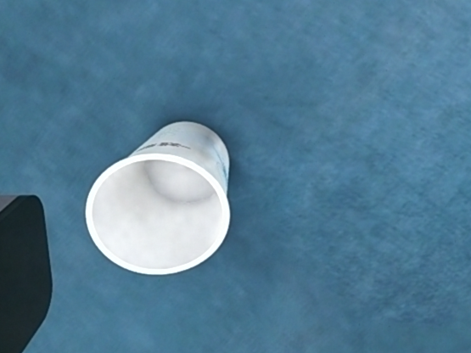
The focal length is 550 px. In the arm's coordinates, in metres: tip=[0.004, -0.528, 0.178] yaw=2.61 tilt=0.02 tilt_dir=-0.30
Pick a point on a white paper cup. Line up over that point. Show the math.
White paper cup: pixel (172, 198)
Spot straight below the gripper: (301, 33)
Error right in the picture ≈ -0.085 m
Error up in the picture ≈ -0.108 m
Picture right, in the arm's axes = (cos(yaw), sin(yaw)) = (cos(2.61), sin(2.61)) = (-0.862, 0.507)
Picture up, in the arm's axes = (-sin(yaw), cos(yaw)) = (-0.507, -0.862)
Move = error right × picture right + error up × picture up = -0.085 × (-0.862, 0.507) + (-0.108) × (-0.507, -0.862) = (0.128, 0.050) m
Goal = tip + move = (0.004, -0.528) + (0.128, 0.050) = (0.132, -0.478) m
Distance to move = √(0.128² + 0.050²) = 0.137 m
Lined up before moving (within 0.02 m)? 0.137 ≥ 0.02, so no
